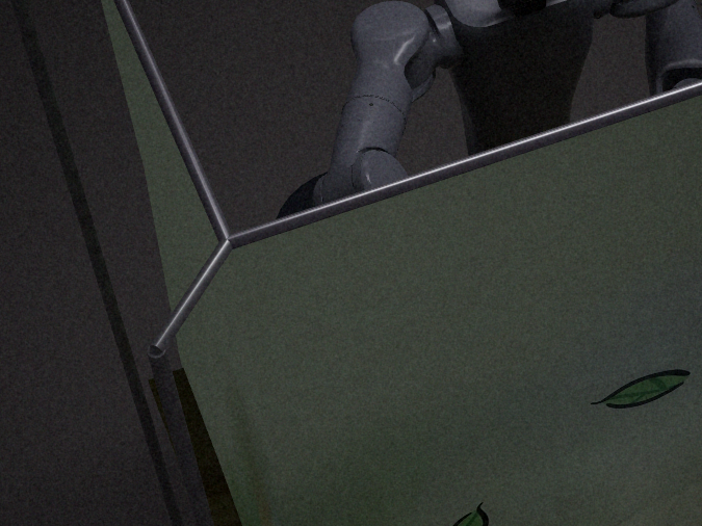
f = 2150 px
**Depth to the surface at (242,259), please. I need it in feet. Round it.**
Around 8 feet.

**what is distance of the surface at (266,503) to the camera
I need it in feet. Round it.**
That's 10 feet.

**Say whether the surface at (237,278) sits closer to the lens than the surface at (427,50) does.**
Yes

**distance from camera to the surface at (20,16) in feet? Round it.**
The depth is 9 feet.

